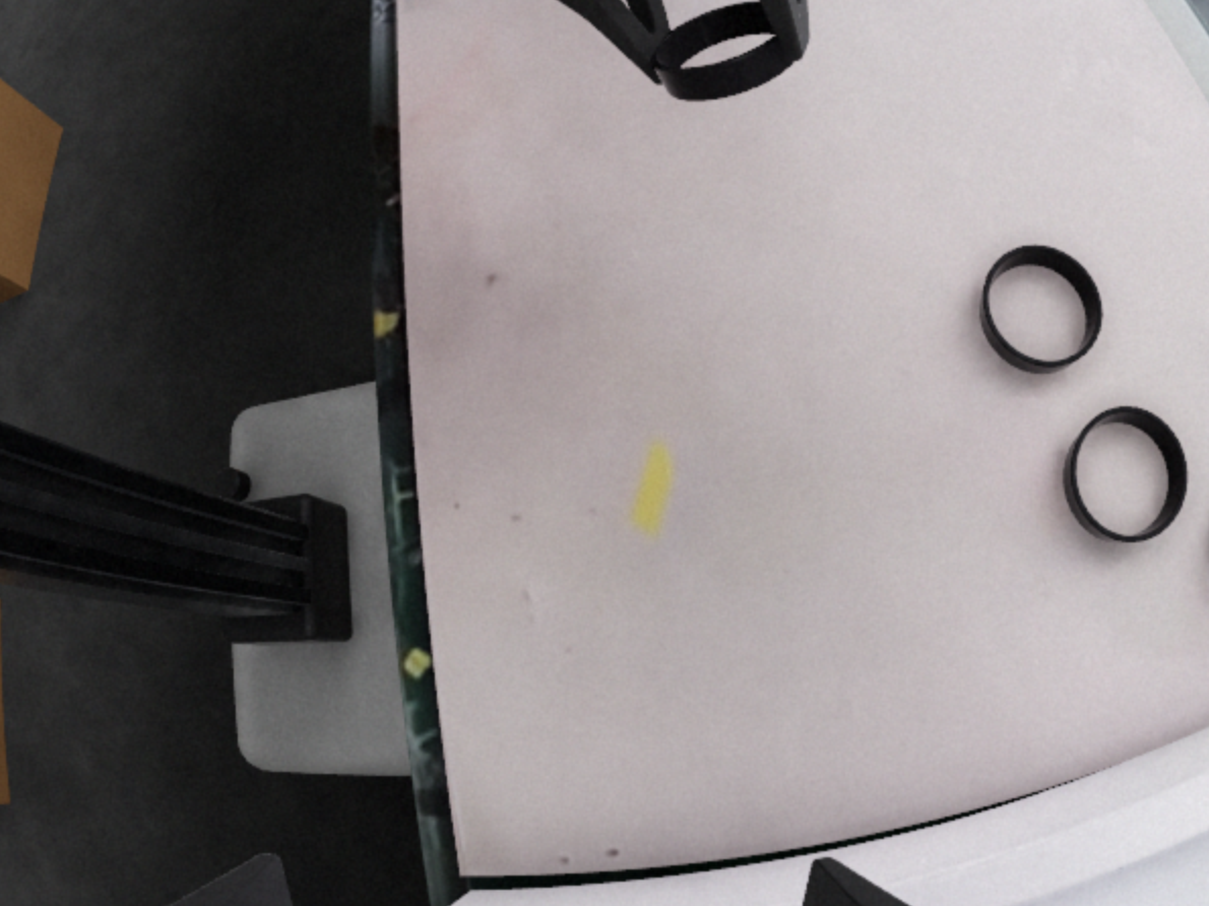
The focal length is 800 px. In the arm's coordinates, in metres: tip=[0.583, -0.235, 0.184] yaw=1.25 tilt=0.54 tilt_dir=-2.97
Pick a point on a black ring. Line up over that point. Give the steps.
Black ring: at (720, 21)
Where the gripper would land: (673, 765)
Offset right in the image: about 0.037 m
Offset up in the image: about 0.219 m
Image right, in the arm's axes = (cos(yaw), sin(yaw)) = (cos(1.25), sin(1.25)) = (0.315, 0.949)
Image up, in the arm's axes = (-sin(yaw), cos(yaw)) = (-0.949, 0.315)
Move = offset right * image right + offset up * image up = 0.037 * (0.315, 0.949) + 0.219 * (-0.949, 0.315) = (-0.196, 0.104) m
Target = tip + move = (0.583, -0.235) + (-0.196, 0.104) = (0.387, -0.131) m
Distance to move = sqrt((-0.196)^2 + 0.104^2) = 0.222 m
Already lined up (within 0.02 m)? 0.222 >= 0.02, so no
